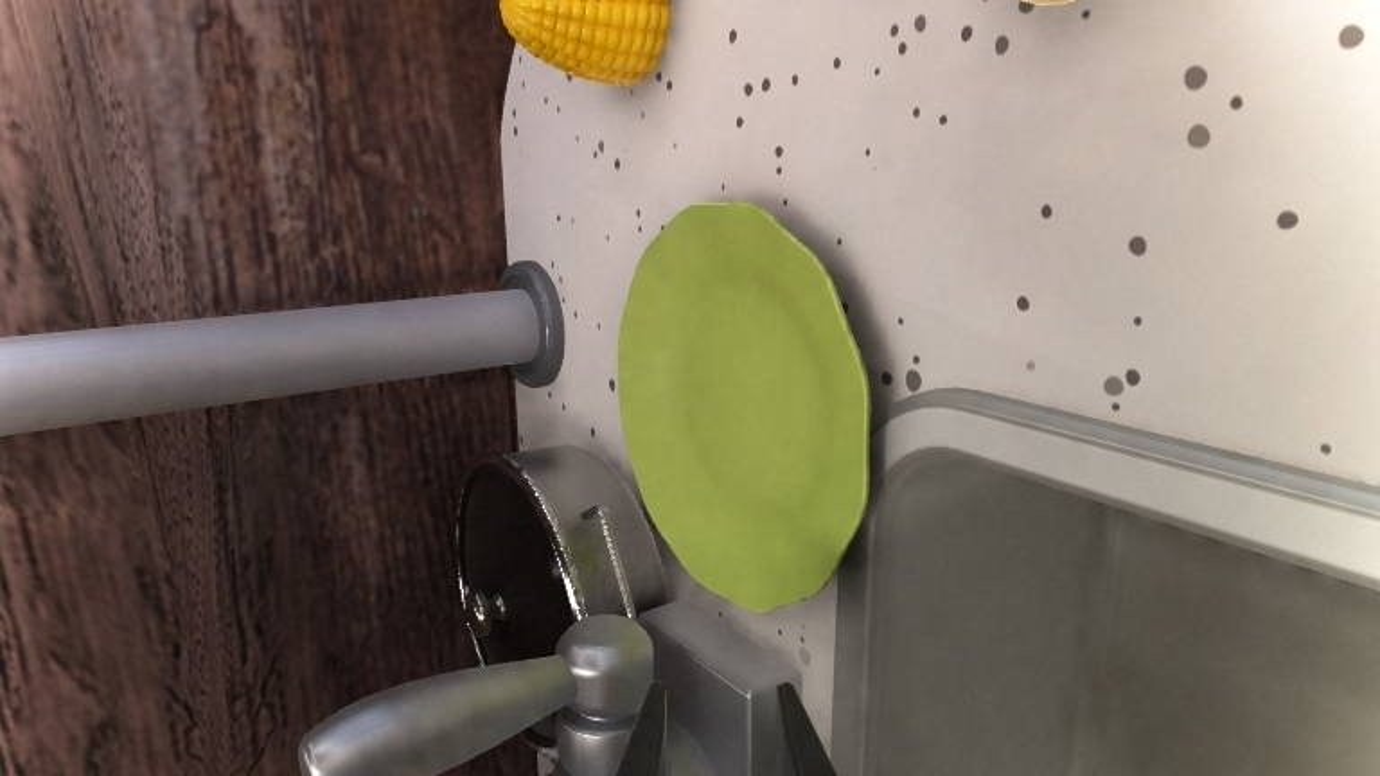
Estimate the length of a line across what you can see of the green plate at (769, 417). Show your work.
Real span: about 9.7 cm
Edges: (735, 201), (754, 610)
Apparent span = sqrt((754 - 735)^2 + (610 - 201)^2) = 409 px
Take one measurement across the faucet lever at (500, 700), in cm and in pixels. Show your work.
Real span: about 7.9 cm
Edges: (300, 767), (651, 650)
Apparent span = sqrt((651 - 300)^2 + (767 - 650)^2) = 370 px
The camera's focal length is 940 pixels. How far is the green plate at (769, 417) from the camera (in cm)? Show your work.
Distance = focal length * real span / apparent span = 940 * 9.7 / 409 = 22.3 cm
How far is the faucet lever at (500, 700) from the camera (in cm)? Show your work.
Distance = focal length * real span / apparent span = 940 * 7.9 / 370 = 20.1 cm
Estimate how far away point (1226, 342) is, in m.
0.14
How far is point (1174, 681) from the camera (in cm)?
22.4
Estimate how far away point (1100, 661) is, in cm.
24.0
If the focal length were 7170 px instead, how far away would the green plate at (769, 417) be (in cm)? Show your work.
Distance = focal length * real span / apparent span = 7170 * 9.7 / 409 = 170.0 cm
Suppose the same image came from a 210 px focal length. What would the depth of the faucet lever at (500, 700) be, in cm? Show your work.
Distance = focal length * real span / apparent span = 210 * 7.9 / 370 = 4.5 cm
